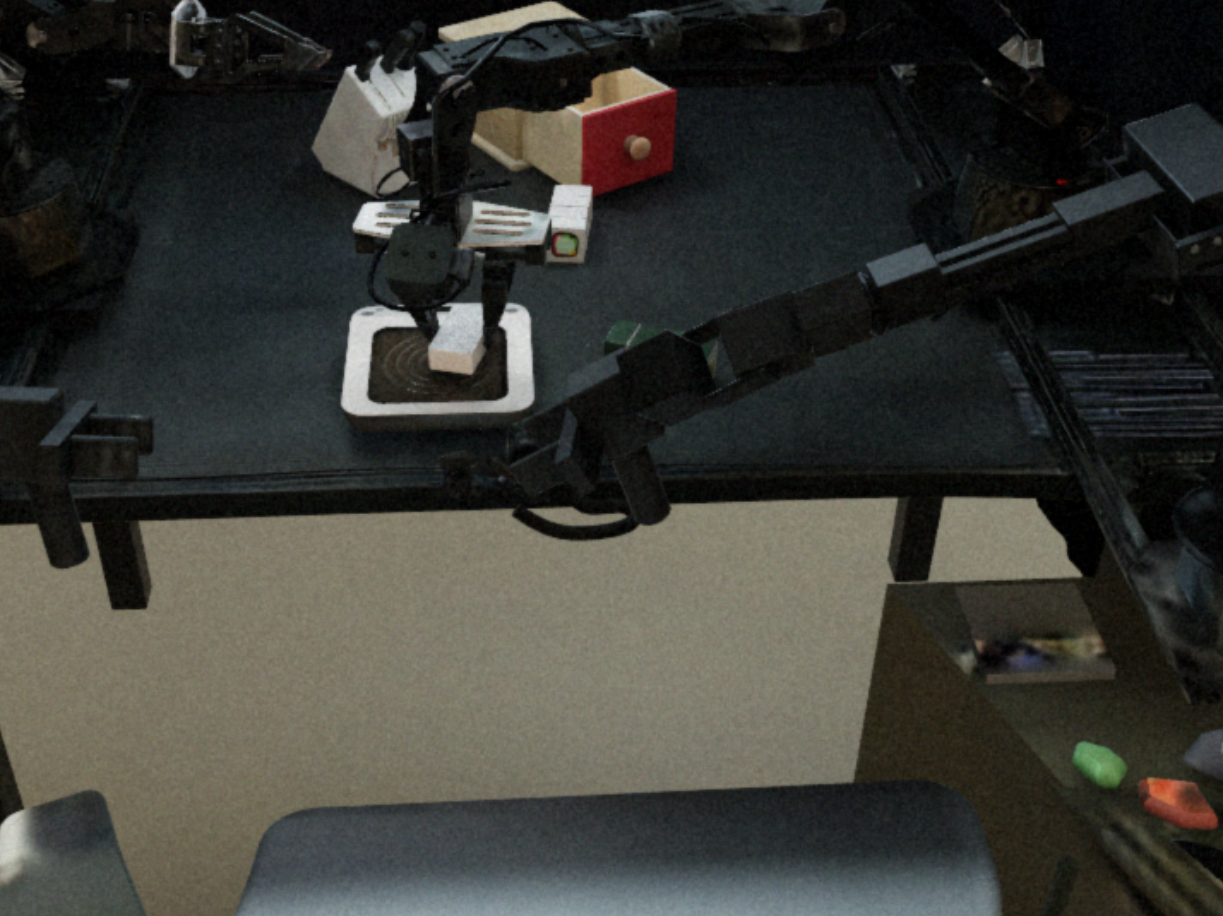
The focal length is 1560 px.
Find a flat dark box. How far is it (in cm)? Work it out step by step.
Pixel: (1038, 613)
Opposite edges: (967, 635), (1097, 630)
Size in pixels = √((1097 - 967)² + (635 - 630)²) = 130 px
True size ≈ 11.2 cm
Distance = focal length × true size / size in pixels = 1560 × 11.2 / 130 = 134.4 cm
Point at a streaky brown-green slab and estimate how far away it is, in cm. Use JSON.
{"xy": [1177, 887], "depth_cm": 112.5}
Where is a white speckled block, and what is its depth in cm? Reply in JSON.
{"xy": [458, 350], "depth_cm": 125.0}
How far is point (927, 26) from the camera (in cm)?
128.7
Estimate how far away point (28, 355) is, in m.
1.33
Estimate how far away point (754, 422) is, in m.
1.28
